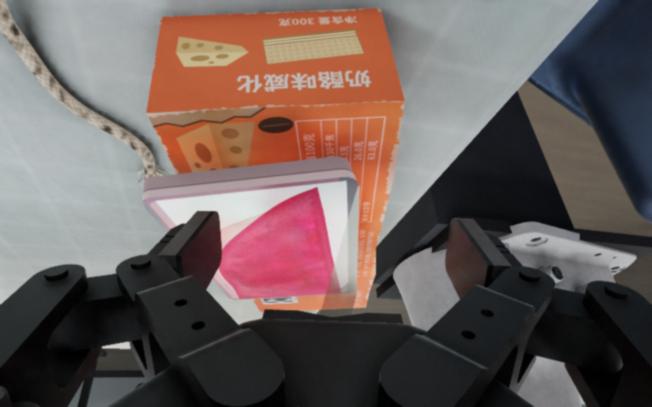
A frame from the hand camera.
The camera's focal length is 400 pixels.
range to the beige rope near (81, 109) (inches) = 7.3
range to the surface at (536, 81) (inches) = 15.3
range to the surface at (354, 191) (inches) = 5.8
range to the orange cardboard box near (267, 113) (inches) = 5.0
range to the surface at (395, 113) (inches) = 5.1
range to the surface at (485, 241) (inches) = 4.9
